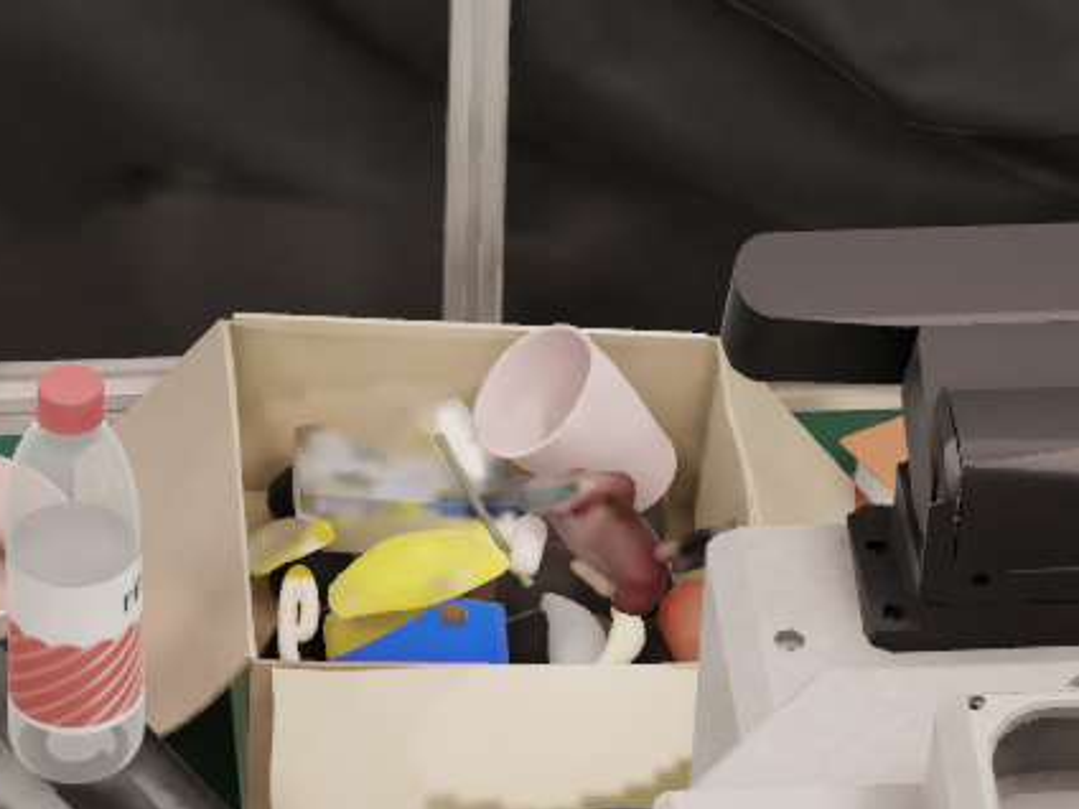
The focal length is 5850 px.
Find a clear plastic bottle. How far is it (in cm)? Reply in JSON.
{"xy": [87, 479], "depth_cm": 260.4}
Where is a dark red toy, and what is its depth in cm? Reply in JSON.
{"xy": [589, 522], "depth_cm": 292.4}
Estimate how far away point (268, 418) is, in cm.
303.6
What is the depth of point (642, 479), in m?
2.976
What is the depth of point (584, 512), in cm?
292.5
